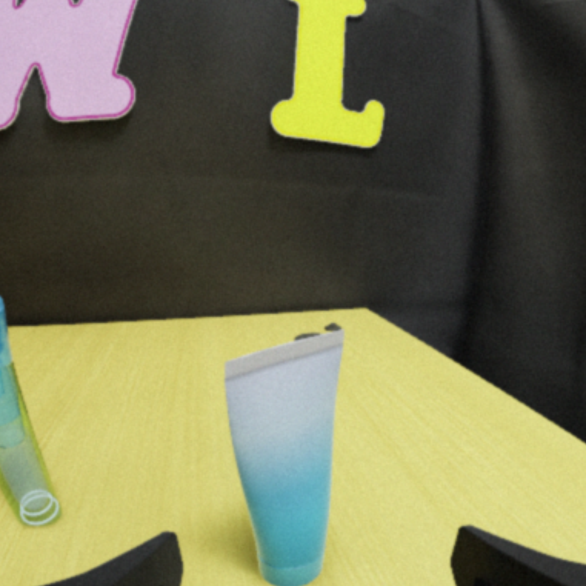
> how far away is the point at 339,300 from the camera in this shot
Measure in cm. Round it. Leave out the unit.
67
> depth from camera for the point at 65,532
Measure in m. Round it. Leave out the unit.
0.16
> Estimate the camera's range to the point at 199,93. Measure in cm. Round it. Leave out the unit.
46
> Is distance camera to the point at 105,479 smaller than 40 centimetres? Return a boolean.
True
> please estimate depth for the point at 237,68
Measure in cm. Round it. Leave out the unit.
47
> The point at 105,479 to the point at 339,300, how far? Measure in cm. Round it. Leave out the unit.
52
